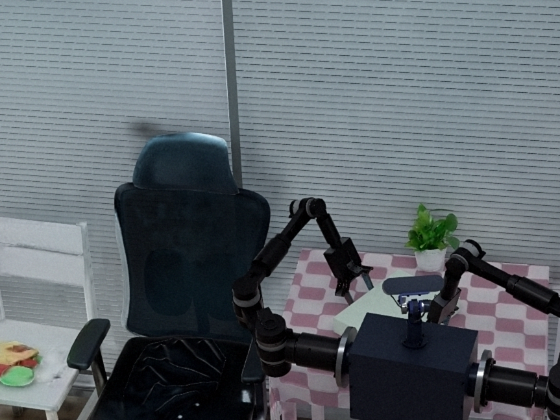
Given the green plant near [429, 261] and point [409, 345], return the one closer to the camera.

point [409, 345]

Given point [302, 361] and point [28, 250], return the one closer to the camera.

point [302, 361]

Given the green oval toy near [11, 373] and point [453, 337], return the one closer to the camera.

point [453, 337]

